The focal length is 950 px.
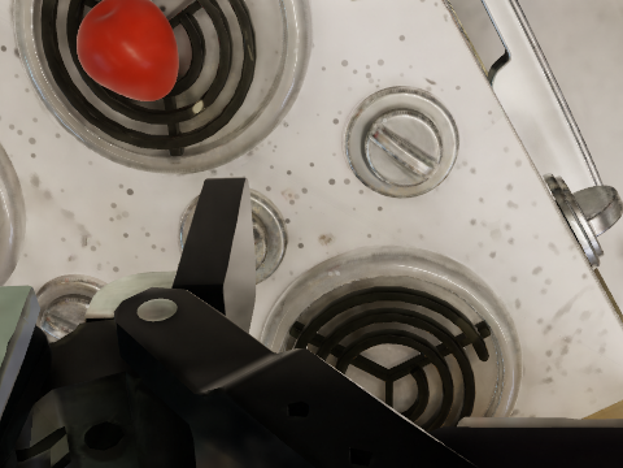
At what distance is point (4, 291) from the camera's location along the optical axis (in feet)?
0.36

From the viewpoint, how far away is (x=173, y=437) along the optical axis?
116 millimetres

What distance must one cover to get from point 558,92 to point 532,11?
43.1 cm

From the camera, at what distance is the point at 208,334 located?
109 mm

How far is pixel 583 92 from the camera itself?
0.99 m

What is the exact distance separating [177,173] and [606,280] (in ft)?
2.45

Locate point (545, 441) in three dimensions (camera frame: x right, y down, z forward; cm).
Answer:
(2.3, 2.0, 9.4)

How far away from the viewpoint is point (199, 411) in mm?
101

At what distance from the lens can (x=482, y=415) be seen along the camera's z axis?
19.38 inches

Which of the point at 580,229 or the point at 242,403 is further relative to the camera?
the point at 580,229

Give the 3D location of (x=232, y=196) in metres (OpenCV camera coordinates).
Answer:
(-0.012, -0.006, 0.145)

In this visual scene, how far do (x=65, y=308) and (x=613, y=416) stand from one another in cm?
28.4

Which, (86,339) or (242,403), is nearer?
(242,403)

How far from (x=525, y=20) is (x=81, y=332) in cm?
47.9

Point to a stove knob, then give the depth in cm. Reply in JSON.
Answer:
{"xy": [409, 151], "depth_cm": 42.6}

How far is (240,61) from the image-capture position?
42.9 cm

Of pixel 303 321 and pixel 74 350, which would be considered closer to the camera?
pixel 74 350

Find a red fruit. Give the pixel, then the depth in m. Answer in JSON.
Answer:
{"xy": [143, 68], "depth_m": 0.384}

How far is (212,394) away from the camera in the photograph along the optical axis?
0.10 meters
